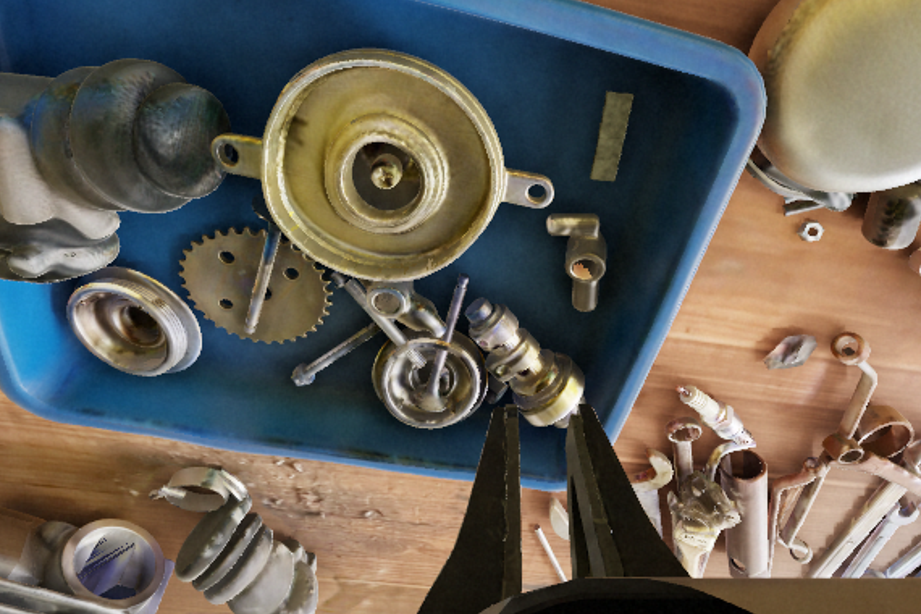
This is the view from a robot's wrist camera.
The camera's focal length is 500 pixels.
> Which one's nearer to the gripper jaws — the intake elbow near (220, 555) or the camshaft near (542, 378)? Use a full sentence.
Given the intake elbow near (220, 555) and the camshaft near (542, 378), the closer one to the gripper is the camshaft.
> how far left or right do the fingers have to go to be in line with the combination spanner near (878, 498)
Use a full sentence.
The lateral move that lines the hand up with the combination spanner near (878, 498) is 7.8 inches to the right.
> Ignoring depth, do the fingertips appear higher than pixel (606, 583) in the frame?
Yes.
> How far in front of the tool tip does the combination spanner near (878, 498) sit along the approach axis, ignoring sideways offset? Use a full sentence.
The forward distance from the fingertips along the gripper's axis to the combination spanner near (878, 498) is 2.4 inches.
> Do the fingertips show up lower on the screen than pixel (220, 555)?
No.
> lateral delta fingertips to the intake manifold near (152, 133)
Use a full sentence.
Measured sideways from the fingers, the position of the intake manifold near (152, 133) is 4.1 inches to the left.
